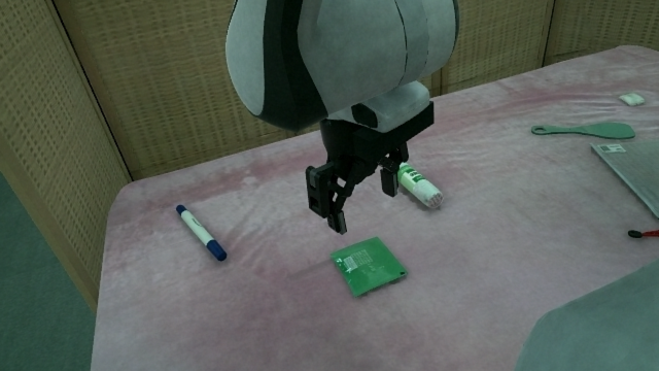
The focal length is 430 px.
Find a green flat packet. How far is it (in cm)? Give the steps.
Pixel: (365, 269)
Edges: (343, 275), (392, 253)
Size in the image = sqrt((392 - 343)^2 + (275 - 253)^2) = 54 px
Actual size: about 8.4 cm
Depth = focal length * actual size / size in the image = 430 * 8.4 / 54 = 66.9 cm
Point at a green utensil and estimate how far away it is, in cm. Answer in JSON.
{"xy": [603, 130], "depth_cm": 86.9}
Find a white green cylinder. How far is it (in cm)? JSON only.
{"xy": [408, 180], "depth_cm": 76.3}
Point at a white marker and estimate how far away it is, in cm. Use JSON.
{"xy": [186, 218], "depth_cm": 76.1}
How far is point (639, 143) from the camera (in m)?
0.824
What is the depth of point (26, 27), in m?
0.808
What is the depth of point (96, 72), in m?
1.061
